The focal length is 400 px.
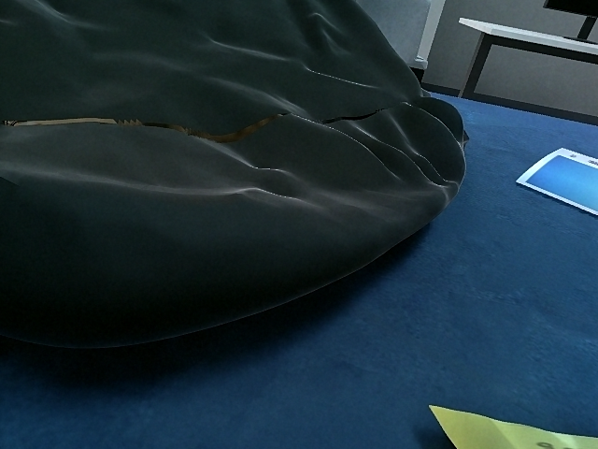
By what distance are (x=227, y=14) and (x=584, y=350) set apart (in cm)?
22.6

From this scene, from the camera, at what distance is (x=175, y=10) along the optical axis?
19.7cm

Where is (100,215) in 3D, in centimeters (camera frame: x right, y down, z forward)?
(-4.0, -0.2, 8.1)

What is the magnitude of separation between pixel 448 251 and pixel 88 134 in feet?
0.501

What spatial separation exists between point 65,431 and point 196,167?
0.075m

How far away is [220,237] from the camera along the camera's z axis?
0.291ft

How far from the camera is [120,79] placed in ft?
0.486

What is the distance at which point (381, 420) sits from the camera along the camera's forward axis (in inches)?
4.25

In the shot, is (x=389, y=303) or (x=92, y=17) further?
(x=92, y=17)

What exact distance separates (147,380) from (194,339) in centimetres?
1.8

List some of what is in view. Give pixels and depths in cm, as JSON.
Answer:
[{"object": "picture card", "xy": [557, 176], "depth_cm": 29.5}]

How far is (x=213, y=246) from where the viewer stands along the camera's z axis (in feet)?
0.288

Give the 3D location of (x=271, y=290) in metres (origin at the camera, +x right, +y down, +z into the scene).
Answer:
(-0.007, 0.016, 0.097)

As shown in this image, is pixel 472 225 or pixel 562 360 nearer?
pixel 562 360

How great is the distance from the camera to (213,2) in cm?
22.1

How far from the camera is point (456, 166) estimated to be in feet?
0.639

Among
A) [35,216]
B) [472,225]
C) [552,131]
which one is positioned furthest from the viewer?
[552,131]

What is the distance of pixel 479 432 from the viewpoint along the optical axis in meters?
0.098
